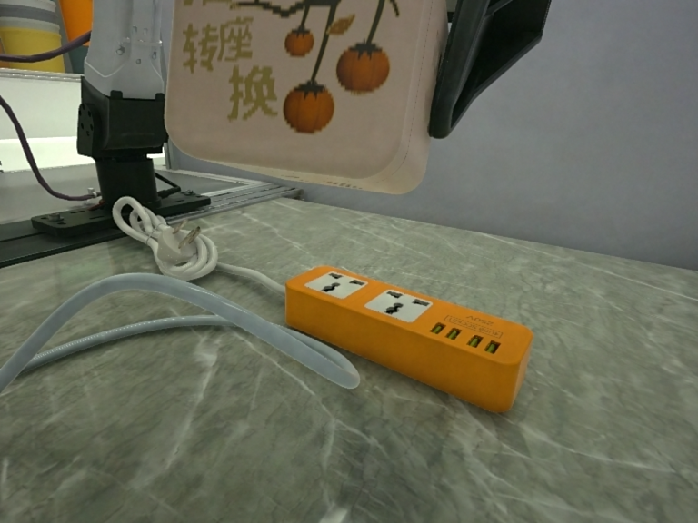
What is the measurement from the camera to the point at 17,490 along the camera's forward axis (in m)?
0.161

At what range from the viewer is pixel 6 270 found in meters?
0.362

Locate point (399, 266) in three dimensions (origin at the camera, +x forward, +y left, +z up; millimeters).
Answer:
(406, -51, -5)

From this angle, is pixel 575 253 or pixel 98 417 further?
pixel 575 253

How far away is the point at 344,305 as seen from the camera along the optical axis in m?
0.253

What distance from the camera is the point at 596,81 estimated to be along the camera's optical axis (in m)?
0.462

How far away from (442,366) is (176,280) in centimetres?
14.6

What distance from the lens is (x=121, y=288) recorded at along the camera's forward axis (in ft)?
0.523

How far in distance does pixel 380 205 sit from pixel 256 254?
30.3 centimetres

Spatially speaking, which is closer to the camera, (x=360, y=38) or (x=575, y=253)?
(x=360, y=38)

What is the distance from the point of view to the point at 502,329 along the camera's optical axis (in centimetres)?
23.4

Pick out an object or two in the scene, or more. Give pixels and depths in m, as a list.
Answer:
- white plug (170,247): 0.340 m
- orange power strip (418,324): 0.235 m

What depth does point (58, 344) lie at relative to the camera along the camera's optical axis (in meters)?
0.257

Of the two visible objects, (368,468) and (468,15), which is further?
(368,468)

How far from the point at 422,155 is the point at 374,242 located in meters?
0.360

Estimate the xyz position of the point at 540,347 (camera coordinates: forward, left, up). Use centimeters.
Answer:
(27.4, -13.1, -5.9)

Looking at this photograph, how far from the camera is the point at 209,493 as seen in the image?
0.163 m
